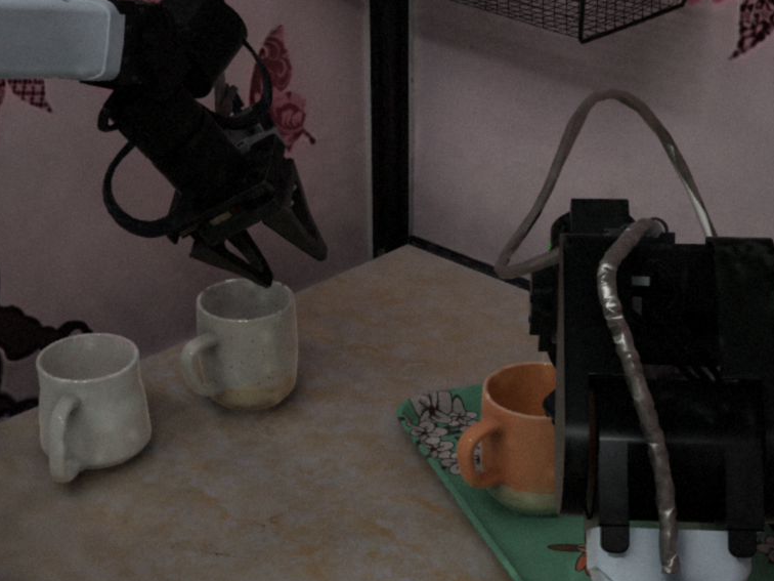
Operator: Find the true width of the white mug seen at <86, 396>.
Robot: 0.09 metres
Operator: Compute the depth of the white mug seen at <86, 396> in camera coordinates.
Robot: 1.21 metres
